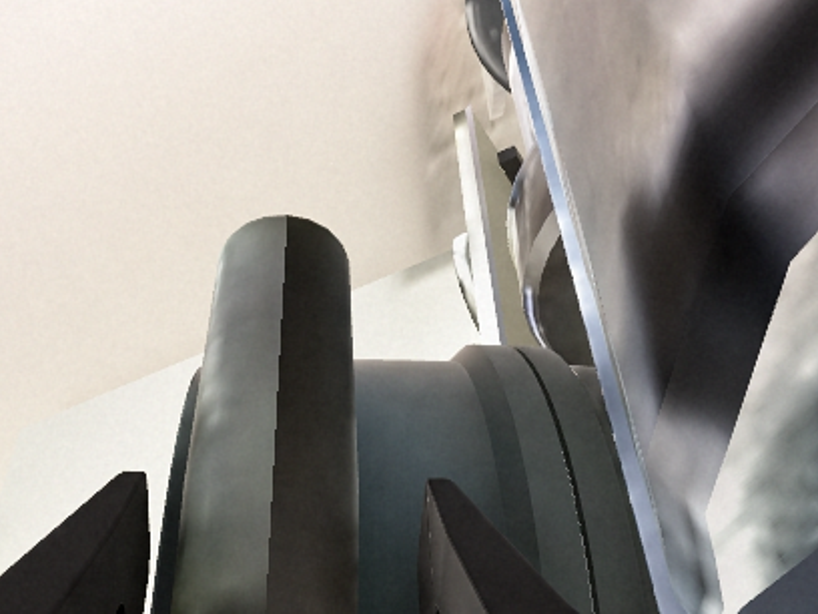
**Are you pointing at the surface at (450, 408) closely enough that the miss is under 5 cm? Return a boolean.**
True

**How far is the surface at (542, 291) from the end effector fingertips? I need it in centimeters.**
29.8

**Please estimate how far the surface at (450, 408) lies ahead of the gripper tips along its pointing axis. I need it in centimeters.**
2.7

